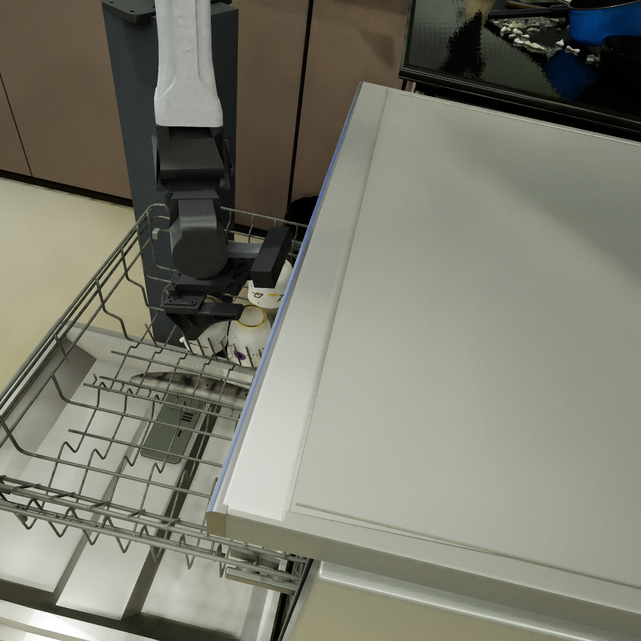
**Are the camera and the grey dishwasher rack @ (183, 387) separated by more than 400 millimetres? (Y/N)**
Y

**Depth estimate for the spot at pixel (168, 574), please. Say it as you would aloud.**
Eight hundred twenty-five millimetres

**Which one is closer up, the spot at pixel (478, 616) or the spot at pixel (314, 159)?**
The spot at pixel (478, 616)

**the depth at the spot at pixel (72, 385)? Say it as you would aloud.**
One thousand thirty-eight millimetres

